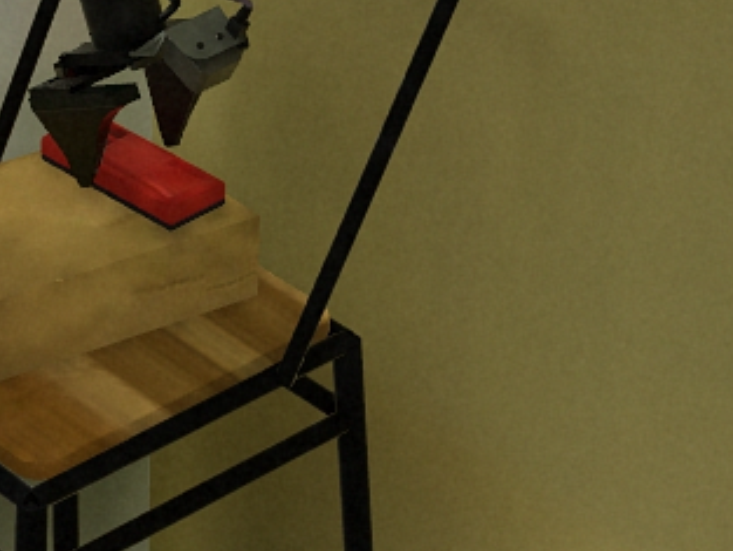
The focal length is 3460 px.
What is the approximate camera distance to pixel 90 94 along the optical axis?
2.506 metres

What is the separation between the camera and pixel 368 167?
8.302ft

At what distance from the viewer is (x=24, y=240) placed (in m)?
2.554

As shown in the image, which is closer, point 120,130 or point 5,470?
point 5,470

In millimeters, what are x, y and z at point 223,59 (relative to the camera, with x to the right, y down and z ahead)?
(-103, -155, 2484)

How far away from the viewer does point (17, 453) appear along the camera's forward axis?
245.4 centimetres

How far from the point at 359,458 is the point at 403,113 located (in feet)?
0.989

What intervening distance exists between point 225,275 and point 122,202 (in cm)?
9.5

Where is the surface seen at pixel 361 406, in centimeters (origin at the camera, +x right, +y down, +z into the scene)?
(-0.4, 10.0, 264.9)

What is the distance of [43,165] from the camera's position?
2643 millimetres

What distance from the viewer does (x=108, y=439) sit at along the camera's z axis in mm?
2482

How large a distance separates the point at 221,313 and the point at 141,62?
0.217m

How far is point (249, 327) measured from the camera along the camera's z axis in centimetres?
259.9

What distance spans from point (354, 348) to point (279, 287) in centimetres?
7.9

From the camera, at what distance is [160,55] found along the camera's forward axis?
2523 mm

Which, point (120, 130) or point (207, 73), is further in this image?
point (120, 130)
